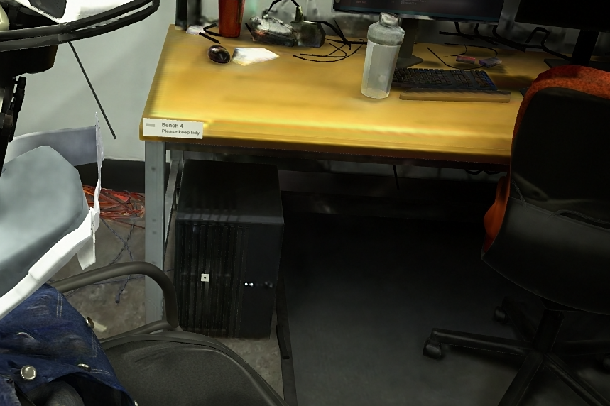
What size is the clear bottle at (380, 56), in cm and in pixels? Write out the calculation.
Real size ~ 24.1 cm
Opposite edges: (371, 97), (390, 12)
Size in pixels = sqrt((390 - 371)**2 + (97 - 12)**2) = 87 px
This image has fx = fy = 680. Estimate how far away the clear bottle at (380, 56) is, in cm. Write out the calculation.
Depth = focal length * real size / size in pixels = 680 * 24.1 / 87 = 188.4 cm
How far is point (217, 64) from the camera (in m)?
2.117
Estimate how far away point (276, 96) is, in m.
1.924
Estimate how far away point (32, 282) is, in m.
0.525
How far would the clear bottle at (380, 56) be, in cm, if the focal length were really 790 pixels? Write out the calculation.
Depth = focal length * real size / size in pixels = 790 * 24.1 / 87 = 218.8 cm
